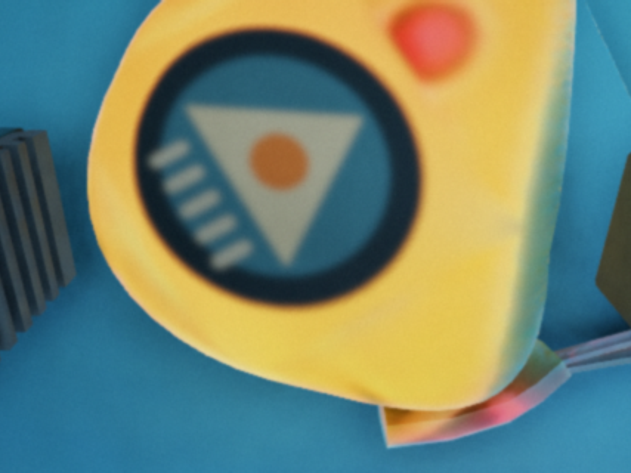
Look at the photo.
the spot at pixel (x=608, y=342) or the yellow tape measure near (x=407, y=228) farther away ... spot at pixel (x=608, y=342)
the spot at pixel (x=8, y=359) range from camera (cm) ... 10.0
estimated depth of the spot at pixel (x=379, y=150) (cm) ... 6.5
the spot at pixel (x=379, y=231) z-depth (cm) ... 6.4
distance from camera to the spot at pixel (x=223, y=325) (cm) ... 6.5
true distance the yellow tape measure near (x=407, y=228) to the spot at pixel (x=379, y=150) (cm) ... 1.0
